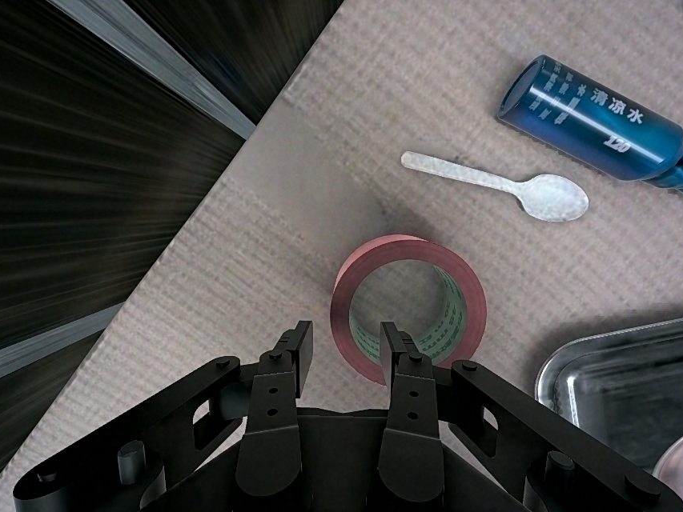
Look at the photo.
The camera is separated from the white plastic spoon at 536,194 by 21.2cm.
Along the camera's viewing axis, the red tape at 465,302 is 17.9cm out.
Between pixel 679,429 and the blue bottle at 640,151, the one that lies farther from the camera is pixel 679,429.
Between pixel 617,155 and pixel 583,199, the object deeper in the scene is pixel 583,199.
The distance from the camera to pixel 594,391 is 23.1cm.
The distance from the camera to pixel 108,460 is 6.4cm.
